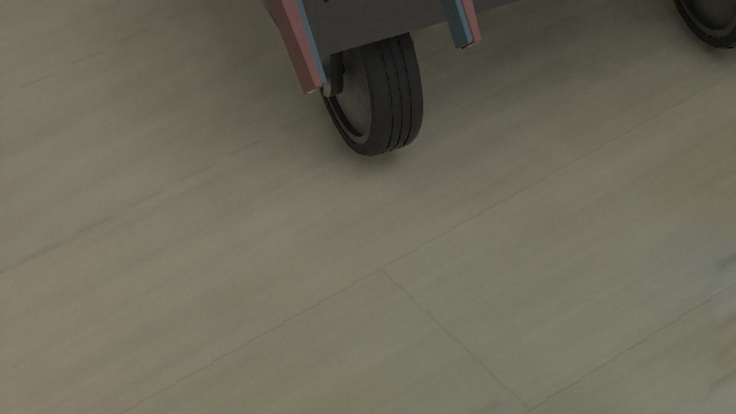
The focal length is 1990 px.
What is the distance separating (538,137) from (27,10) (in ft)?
1.711

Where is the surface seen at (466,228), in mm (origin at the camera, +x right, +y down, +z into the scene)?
(85, 18, 1728)

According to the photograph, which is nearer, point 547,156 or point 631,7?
point 547,156

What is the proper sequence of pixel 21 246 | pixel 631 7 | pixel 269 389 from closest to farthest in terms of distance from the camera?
pixel 269 389 → pixel 21 246 → pixel 631 7

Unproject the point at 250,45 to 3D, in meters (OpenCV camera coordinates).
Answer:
(-0.113, -0.155, 1.903)

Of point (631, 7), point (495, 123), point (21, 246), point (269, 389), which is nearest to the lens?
point (269, 389)

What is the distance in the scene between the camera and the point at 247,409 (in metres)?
1.583

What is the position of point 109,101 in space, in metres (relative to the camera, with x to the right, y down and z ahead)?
(-0.240, -0.098, 1.846)

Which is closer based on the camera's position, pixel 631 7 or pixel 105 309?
pixel 105 309

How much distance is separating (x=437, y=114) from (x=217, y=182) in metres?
0.217

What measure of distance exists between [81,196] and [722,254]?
56.2 cm

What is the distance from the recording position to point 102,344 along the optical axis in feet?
5.357

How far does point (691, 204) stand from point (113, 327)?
1.694 ft

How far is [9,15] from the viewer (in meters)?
1.936

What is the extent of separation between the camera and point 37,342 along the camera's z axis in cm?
163.5

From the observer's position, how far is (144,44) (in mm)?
1905

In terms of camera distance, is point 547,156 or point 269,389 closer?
point 269,389

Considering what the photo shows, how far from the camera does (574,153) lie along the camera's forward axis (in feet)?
5.889

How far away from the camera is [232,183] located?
1768 millimetres

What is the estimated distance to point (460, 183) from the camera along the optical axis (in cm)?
176.8

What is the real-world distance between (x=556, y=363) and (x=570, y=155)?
249 millimetres

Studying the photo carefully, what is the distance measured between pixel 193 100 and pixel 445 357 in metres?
0.387

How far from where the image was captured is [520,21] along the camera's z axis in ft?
6.328
